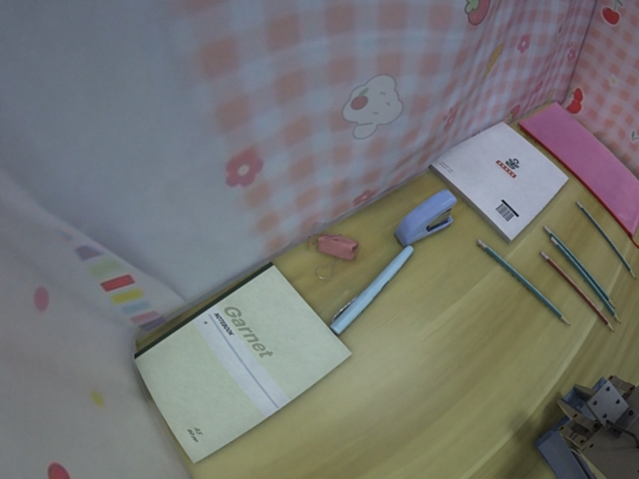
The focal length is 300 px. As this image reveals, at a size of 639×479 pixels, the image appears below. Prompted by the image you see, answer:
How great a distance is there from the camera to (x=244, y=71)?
0.608 feet

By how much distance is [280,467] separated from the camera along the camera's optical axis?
0.254 metres

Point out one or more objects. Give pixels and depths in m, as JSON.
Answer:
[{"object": "pink folder", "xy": [623, 200], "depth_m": 0.401}, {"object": "light blue stapler", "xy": [419, 219], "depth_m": 0.354}, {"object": "teal pencil", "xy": [608, 239], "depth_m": 0.358}, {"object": "light blue pen", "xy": [345, 317], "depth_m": 0.327}, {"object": "white book", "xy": [505, 178], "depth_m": 0.428}, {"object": "notebook", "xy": [229, 343], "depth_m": 0.327}]

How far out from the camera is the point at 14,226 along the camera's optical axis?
0.128 m

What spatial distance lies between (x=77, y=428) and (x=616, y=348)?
63.6cm

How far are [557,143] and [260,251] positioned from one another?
63.8cm

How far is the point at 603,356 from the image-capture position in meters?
0.271

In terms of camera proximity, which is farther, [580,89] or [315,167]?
[580,89]

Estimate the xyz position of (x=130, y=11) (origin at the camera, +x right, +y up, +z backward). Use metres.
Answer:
(-0.103, 0.125, -0.108)

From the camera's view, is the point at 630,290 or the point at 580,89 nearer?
the point at 630,290

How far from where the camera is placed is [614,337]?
28.0cm

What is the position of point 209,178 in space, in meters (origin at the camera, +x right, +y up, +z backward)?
(-0.091, 0.051, -0.236)

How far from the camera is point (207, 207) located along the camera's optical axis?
0.838 ft

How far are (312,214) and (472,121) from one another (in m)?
0.341

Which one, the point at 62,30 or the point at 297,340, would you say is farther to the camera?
the point at 297,340

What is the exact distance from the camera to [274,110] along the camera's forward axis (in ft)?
0.750

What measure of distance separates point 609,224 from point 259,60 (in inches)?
24.69

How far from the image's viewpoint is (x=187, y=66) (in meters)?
0.156
